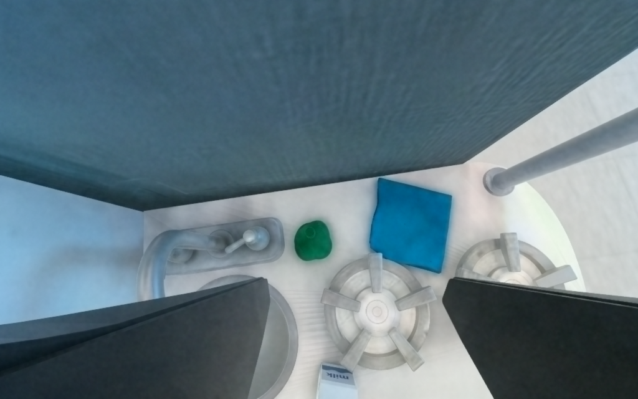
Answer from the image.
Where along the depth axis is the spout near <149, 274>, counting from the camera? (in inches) 7.2 inches
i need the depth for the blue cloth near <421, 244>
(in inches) 13.0 inches
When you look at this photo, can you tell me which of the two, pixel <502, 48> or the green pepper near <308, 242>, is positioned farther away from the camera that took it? the green pepper near <308, 242>
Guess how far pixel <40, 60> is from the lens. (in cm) 12.7 centimeters
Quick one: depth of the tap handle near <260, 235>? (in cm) 30.4 centimeters
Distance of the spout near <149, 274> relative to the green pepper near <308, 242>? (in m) 0.171 meters
